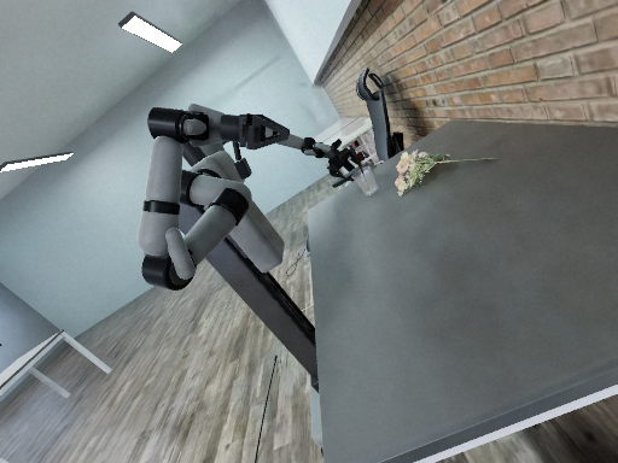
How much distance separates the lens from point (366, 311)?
626mm

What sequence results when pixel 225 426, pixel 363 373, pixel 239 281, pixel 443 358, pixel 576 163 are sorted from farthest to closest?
pixel 225 426 > pixel 239 281 > pixel 576 163 > pixel 363 373 > pixel 443 358

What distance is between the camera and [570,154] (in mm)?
660

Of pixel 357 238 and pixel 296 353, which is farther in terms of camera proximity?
pixel 296 353

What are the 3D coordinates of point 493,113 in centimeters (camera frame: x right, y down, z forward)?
(66.6, -42.6, 104.2)

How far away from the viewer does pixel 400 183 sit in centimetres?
102.5

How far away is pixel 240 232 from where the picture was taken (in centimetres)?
92.2

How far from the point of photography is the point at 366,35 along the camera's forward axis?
69.15 inches

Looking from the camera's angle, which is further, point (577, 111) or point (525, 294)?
point (577, 111)

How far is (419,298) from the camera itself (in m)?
0.569

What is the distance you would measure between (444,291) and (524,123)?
0.721 metres

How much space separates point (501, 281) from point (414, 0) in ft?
3.752

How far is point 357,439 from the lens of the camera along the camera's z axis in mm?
417

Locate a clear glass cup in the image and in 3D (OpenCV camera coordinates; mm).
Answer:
(365, 180), at (216, -197, 1107)

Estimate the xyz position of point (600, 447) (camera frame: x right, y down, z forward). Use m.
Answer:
(0.810, 0.602, 0.800)

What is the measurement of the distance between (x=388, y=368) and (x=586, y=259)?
348mm

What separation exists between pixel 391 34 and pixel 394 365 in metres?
1.565

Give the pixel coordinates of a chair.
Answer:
(389,144)

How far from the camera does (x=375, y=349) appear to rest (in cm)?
53.0
